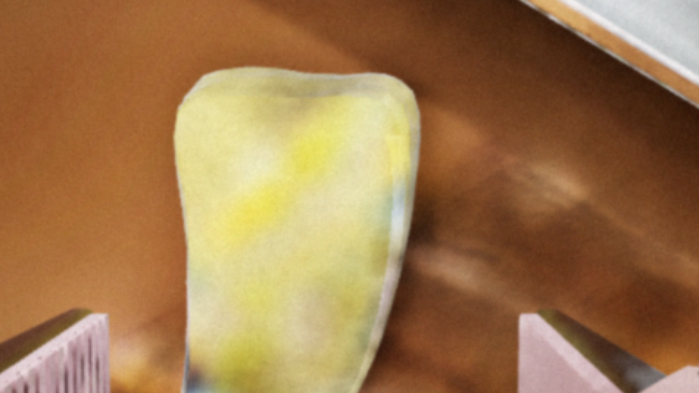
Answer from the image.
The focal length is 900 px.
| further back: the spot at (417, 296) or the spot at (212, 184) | the spot at (417, 296) |
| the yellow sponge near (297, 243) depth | 229 mm |
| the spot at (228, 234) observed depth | 228 mm |
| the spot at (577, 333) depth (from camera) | 135 mm |
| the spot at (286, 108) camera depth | 216 mm |
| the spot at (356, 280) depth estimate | 232 mm |
